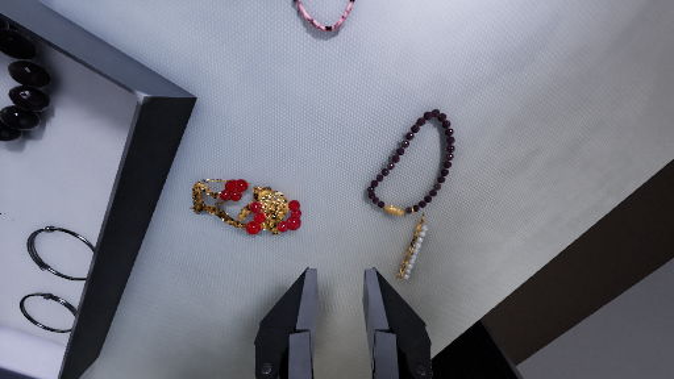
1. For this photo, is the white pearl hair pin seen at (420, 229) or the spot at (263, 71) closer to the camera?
spot at (263, 71)
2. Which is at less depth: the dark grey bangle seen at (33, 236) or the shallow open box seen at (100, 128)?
shallow open box
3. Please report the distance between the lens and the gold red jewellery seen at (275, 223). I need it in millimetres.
172
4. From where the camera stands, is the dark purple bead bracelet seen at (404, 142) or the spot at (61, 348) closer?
dark purple bead bracelet seen at (404, 142)
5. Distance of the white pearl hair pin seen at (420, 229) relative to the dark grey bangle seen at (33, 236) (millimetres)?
308
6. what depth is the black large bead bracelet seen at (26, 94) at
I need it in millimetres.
130
